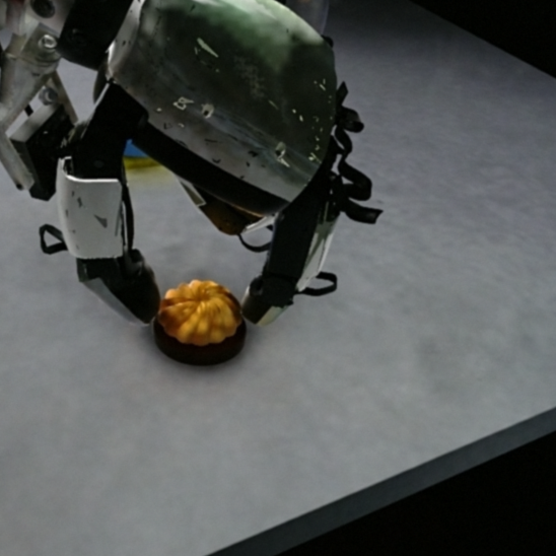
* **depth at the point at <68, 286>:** 37.6 centimeters
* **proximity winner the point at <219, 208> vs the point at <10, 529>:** the point at <10, 529>
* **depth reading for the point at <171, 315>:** 33.3 centimeters
